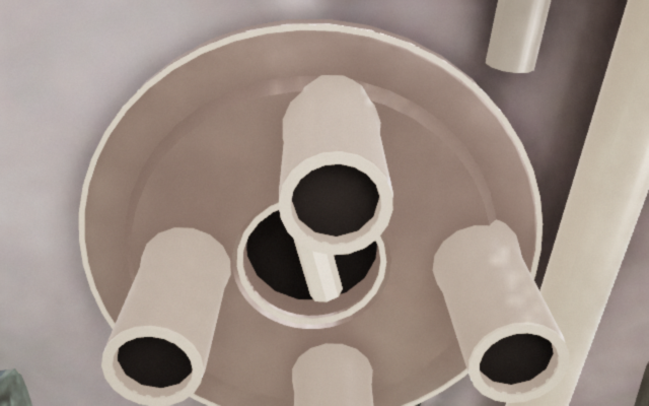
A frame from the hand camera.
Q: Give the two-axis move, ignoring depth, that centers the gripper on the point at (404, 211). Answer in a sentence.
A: Slide 0.015 meters right and 0.010 meters up.
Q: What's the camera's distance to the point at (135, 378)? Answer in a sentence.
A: That's 0.107 meters.
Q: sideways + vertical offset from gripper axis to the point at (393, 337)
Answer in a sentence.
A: You'd move 0.014 meters right and 0.020 meters down.
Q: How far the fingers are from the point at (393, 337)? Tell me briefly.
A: 0.045 meters, roughly.
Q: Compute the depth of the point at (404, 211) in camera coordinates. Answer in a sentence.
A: It's about 0.126 meters away.
